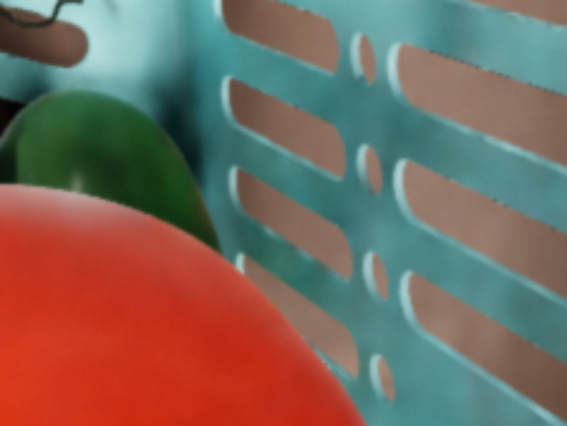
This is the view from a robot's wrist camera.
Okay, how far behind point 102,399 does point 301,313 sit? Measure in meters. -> 0.206
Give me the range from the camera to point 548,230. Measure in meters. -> 0.333
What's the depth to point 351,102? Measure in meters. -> 0.231
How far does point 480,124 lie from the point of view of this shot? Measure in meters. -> 0.321
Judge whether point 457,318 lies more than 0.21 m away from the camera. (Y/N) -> Y.
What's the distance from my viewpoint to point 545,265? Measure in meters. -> 0.335
